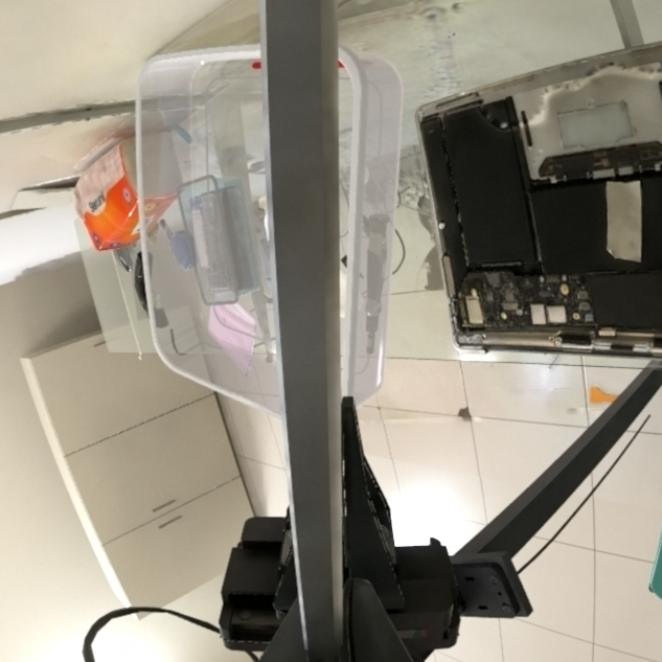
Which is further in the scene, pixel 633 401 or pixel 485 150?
pixel 633 401

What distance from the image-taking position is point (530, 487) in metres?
0.730

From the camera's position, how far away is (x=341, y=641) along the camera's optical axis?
6.2 centimetres

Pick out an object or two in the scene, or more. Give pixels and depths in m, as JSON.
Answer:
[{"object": "beige strip", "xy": [628, 201], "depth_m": 0.313}, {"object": "opened laptop chassis", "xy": [616, 295], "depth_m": 0.336}, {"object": "open silver laptop", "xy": [541, 149], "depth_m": 0.355}]

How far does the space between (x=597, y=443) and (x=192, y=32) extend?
2.683 feet

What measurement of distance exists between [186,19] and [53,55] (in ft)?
0.411

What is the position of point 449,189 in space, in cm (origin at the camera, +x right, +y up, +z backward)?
(9.5, 11.6, -42.4)

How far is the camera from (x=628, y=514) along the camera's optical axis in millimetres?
1264

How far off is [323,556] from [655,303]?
0.343 meters

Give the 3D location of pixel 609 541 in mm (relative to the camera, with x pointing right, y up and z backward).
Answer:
(800, -589, -1328)

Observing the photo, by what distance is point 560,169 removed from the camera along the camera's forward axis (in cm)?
34.8

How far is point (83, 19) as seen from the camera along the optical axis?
0.363 m

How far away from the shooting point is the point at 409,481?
1.932 metres

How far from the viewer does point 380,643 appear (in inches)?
2.50

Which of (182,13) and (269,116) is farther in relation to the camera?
(182,13)

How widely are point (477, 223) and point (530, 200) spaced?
5.0 cm

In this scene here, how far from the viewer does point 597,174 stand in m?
0.327

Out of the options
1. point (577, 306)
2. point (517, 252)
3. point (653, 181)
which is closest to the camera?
point (653, 181)
